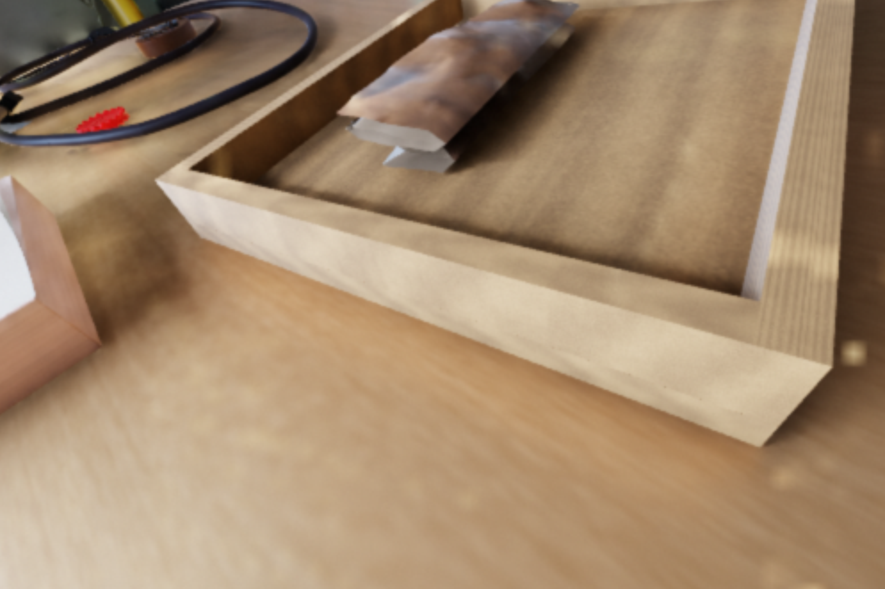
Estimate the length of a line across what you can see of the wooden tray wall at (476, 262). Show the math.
Real size ≈ 12.4 cm
Endpoints: (249, 183), (818, 381)
Size in the image = sqrt((818 - 249)^2 + (381 - 183)^2) = 602 px
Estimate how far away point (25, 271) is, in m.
0.116
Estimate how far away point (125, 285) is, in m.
0.144
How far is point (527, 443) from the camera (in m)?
0.077
